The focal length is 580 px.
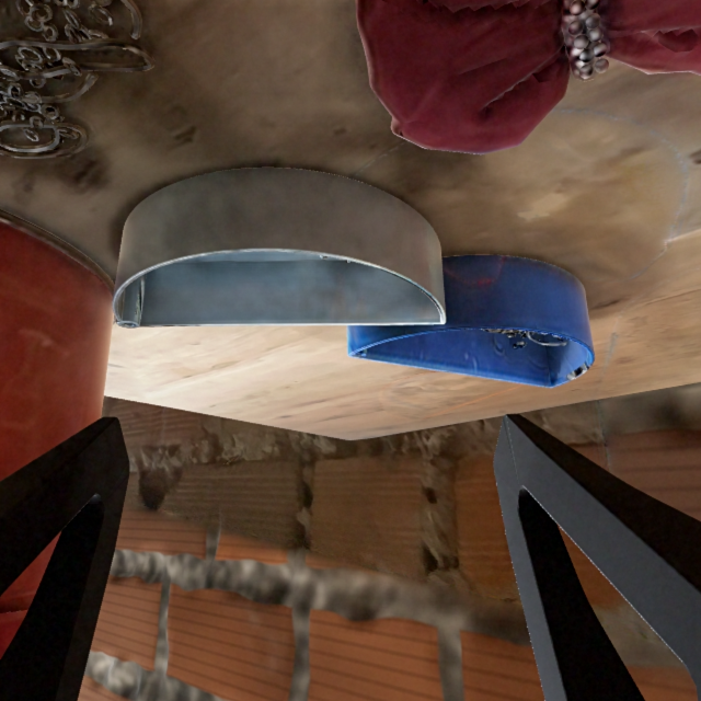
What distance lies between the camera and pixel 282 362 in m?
0.29

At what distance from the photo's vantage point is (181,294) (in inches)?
7.08

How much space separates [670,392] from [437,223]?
26.8 cm

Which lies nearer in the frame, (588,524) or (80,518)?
(588,524)

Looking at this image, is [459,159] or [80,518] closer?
[80,518]

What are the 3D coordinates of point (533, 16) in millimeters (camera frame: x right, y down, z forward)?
(28, -51, 89)

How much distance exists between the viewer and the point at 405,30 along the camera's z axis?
0.297 feet

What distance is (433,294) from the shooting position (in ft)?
0.52

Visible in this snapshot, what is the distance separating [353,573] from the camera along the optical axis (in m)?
0.50

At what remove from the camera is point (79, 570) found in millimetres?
97

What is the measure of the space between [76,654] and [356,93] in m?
0.12

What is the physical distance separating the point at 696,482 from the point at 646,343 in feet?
0.40

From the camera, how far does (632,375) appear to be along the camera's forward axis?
32.3cm

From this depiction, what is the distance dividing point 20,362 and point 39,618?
88 millimetres

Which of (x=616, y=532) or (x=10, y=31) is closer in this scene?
(x=616, y=532)

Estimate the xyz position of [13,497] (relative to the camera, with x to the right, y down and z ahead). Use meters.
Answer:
(-0.045, 0.019, 0.077)

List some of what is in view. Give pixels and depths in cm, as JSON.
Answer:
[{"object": "silver chain necklace", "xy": [70, 15], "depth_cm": 9.8}, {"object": "pale grey half round tray", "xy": [240, 243], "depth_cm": 13.3}]

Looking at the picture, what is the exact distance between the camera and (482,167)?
144 mm
